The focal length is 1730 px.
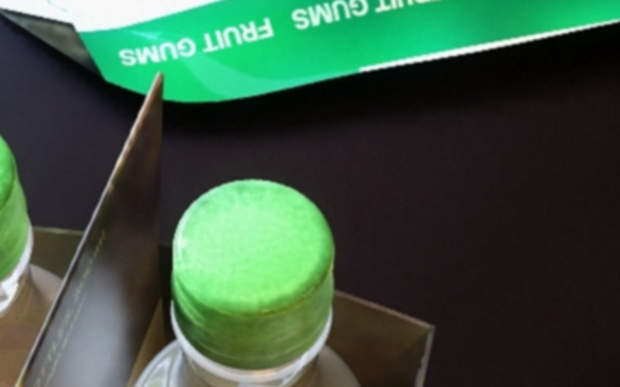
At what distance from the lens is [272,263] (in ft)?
0.864

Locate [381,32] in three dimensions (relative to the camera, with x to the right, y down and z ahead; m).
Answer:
(0.020, -0.045, 0.487)

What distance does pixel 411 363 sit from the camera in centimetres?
33.5

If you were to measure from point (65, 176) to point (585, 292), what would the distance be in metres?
0.143

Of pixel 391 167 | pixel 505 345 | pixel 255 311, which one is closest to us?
pixel 255 311

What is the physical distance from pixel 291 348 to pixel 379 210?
20.0 cm

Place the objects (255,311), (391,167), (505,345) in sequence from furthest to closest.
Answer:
(391,167)
(505,345)
(255,311)

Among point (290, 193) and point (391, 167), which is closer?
point (290, 193)

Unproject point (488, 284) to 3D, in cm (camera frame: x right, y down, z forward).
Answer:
(4.7, 2.4, 45.6)

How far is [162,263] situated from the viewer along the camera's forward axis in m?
0.335

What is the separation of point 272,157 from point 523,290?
7.8 centimetres

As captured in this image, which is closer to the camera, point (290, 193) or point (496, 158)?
point (290, 193)

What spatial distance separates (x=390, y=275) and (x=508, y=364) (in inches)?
1.54

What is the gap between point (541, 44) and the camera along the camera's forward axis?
19.71 inches

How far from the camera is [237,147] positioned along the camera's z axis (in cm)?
47.6

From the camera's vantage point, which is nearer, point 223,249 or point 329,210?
point 223,249

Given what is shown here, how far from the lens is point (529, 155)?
0.479 m

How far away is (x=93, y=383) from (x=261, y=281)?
0.181 feet

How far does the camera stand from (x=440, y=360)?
0.443m

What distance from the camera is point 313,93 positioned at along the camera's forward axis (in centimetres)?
48.8

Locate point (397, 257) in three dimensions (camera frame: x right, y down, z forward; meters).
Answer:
(0.023, 0.017, 0.459)

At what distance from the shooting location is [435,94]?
48.9 centimetres

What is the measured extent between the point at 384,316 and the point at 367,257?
134 mm
